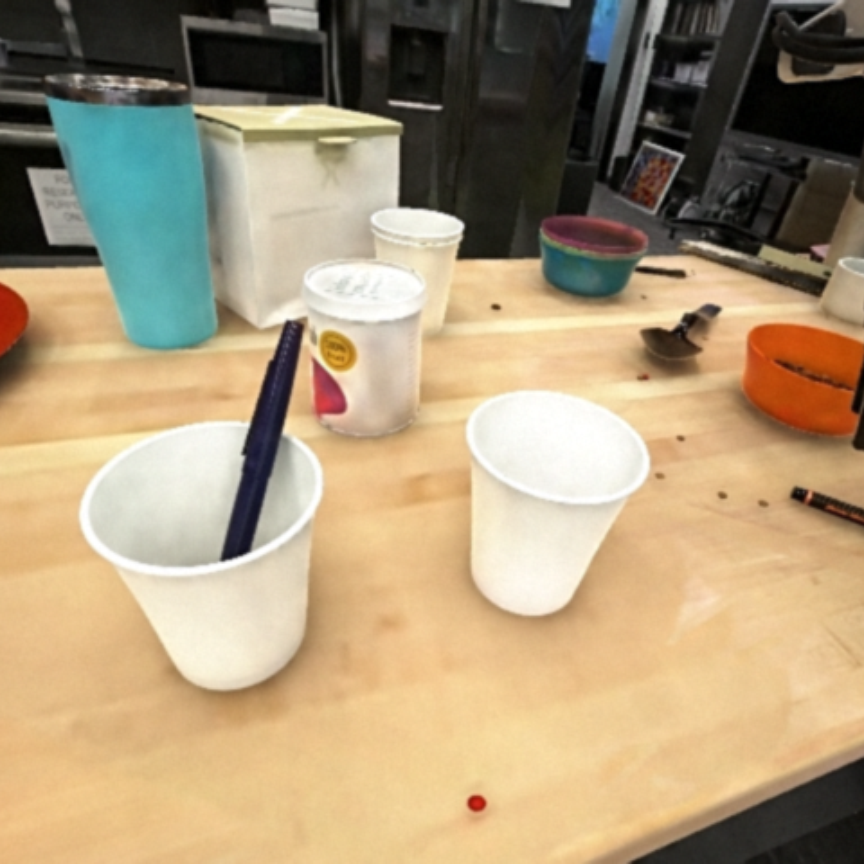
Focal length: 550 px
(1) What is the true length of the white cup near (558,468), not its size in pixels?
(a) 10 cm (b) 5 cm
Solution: a
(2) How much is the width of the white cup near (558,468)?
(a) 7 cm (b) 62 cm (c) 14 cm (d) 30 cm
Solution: a
